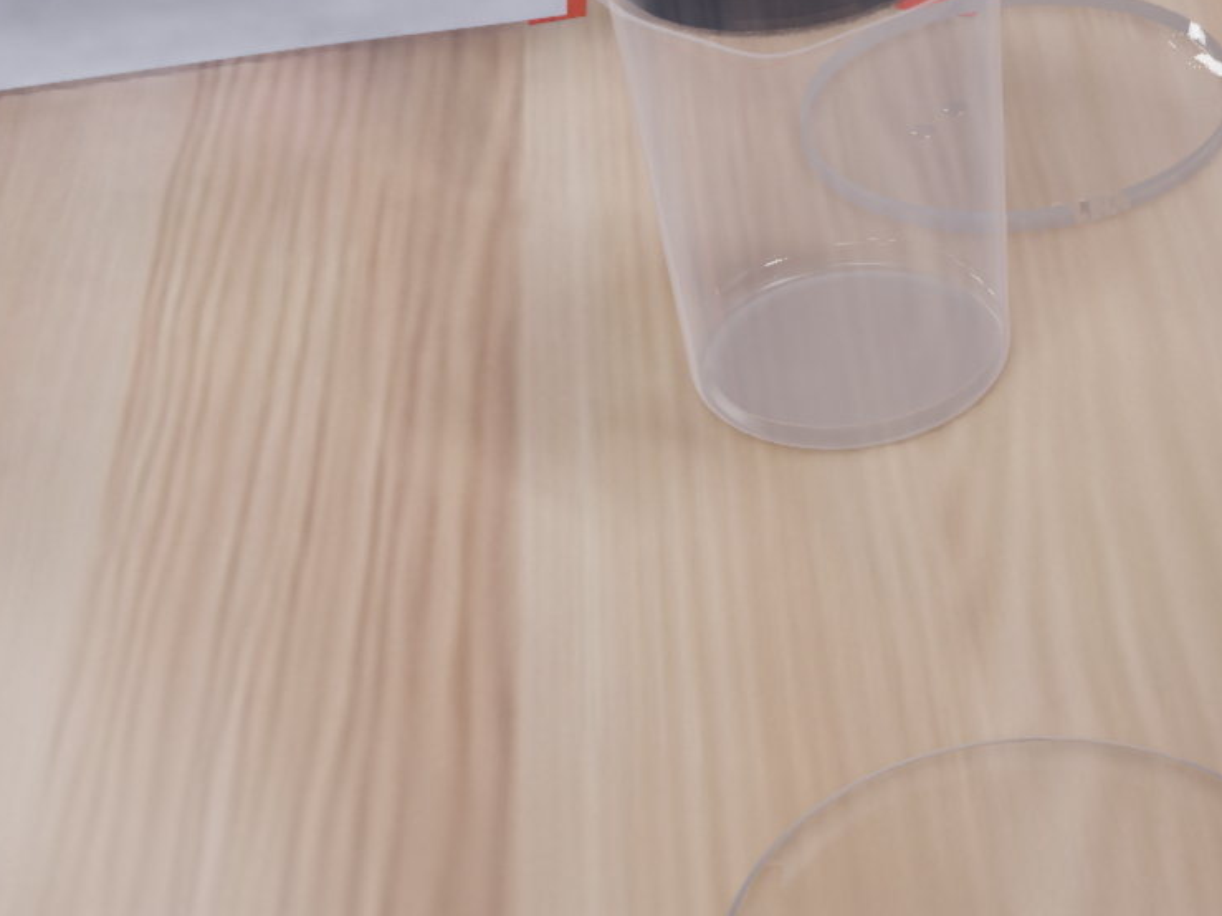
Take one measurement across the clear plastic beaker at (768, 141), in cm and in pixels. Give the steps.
True span ≈ 6.5 cm
Edges: (640, 141), (1003, 141)
Span in pixels = 1003 - 640 = 363 px
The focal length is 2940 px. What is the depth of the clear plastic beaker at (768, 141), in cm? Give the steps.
Distance from the camera = focal length · true span / span in pixels = 2940 · 6.5 / 363 = 52.6 cm
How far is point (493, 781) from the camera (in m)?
0.487
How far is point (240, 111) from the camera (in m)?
0.688
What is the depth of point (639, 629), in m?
0.513
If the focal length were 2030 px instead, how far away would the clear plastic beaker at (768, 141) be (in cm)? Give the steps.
Distance from the camera = focal length · true span / span in pixels = 2030 · 6.5 / 363 = 36.3 cm
